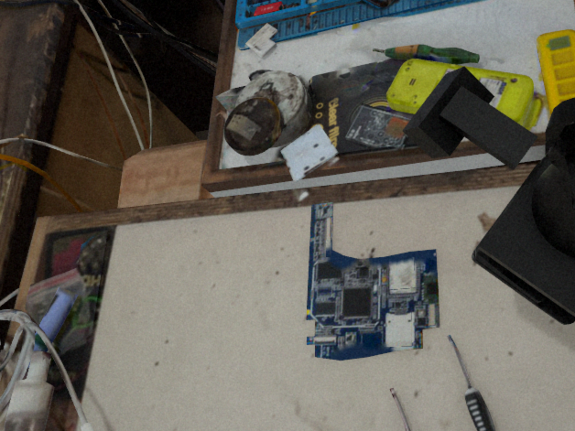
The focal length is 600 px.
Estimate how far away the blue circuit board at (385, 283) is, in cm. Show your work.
Real size ≈ 10.1 cm
Opposite edges: (307, 280), (438, 286)
Size in pixels = sqrt((438 - 307)^2 + (286 - 280)^2) = 131 px
Distance = focal length * real size / size in pixels = 600 * 10.1 / 131 = 46.3 cm
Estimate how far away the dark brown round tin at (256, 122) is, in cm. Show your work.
Real size ≈ 5.2 cm
Opposite edges: (232, 148), (275, 104)
Size in pixels = sqrt((275 - 232)^2 + (148 - 104)^2) = 62 px
Distance = focal length * real size / size in pixels = 600 * 5.2 / 62 = 50.3 cm
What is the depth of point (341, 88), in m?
0.53
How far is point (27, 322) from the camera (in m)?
0.49
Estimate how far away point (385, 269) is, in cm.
45.3
